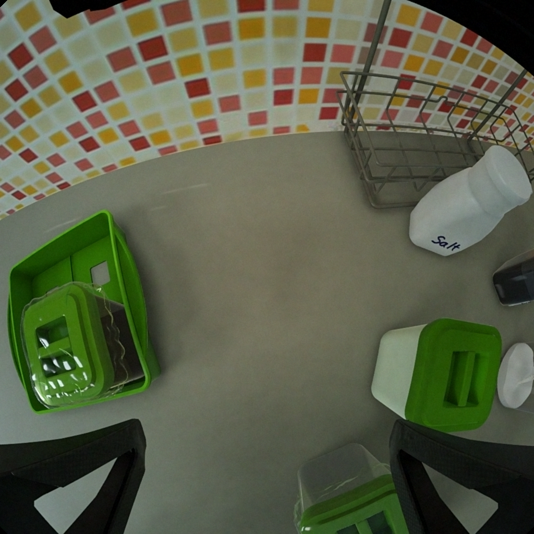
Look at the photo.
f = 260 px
Where is the surface at (150, 361) left-right relative to the gripper fingers, and how far?
1: right 9.2 centimeters 2: left 9.2 centimeters
2: left 9.2 centimeters
In this wrist-cam shot, is the grey wire rack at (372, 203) on the left or the right side of the fingers?
1: right 2: left
1: right
fingers to the white salt bottle located at (444, 210) how far
1: 28.8 centimeters 2: 13.1 centimeters 3: 19.4 centimeters
3: 19.4 centimeters
Relative to where the hand is now, is the soy sauce container located at (83, 327) left or right?
1: right 2: left
2: left
How far must the end effector travel sideways and vertically to aim directly at the surface at (54, 281)?
1: right 23.2 centimeters and up 3.6 centimeters 2: left 23.2 centimeters and up 3.6 centimeters 3: right 23.2 centimeters and down 3.6 centimeters 4: left 23.2 centimeters and down 3.6 centimeters
2: left 23.2 centimeters and up 3.6 centimeters
Compute the distance along the gripper's forward axis from the finger tips to the grey wire rack.
1: 16.0 centimeters 2: 8.9 centimeters 3: 4.9 centimeters 4: 28.8 centimeters
1: 16.0 centimeters
